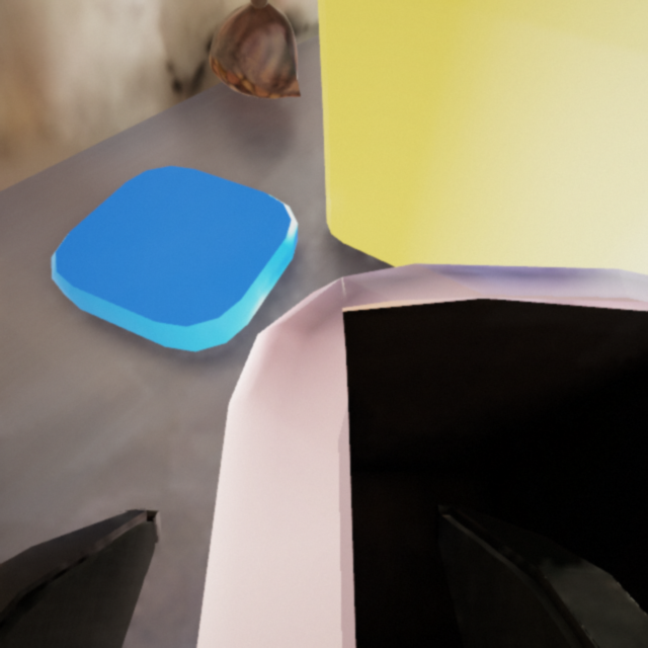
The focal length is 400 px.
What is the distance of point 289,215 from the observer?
23.3cm

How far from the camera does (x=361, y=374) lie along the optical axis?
8.8 cm

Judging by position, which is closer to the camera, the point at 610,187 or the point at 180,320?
the point at 610,187

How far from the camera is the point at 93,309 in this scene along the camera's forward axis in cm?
20.3

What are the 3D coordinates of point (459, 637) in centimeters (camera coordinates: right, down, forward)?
(4.6, 10.6, 13.6)

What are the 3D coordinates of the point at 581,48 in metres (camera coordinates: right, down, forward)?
(0.076, -0.081, 0.118)

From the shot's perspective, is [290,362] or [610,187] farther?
[610,187]

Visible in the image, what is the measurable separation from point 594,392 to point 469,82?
0.11m

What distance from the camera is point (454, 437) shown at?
0.415ft

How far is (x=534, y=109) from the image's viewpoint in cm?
13.7

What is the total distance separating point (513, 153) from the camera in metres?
0.15

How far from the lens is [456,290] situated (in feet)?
0.22

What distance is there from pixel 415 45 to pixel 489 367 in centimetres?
12.0

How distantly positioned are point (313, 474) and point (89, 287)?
19.1 cm

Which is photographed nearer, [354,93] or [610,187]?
[610,187]

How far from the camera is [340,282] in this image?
0.07m

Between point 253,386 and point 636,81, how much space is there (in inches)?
5.56
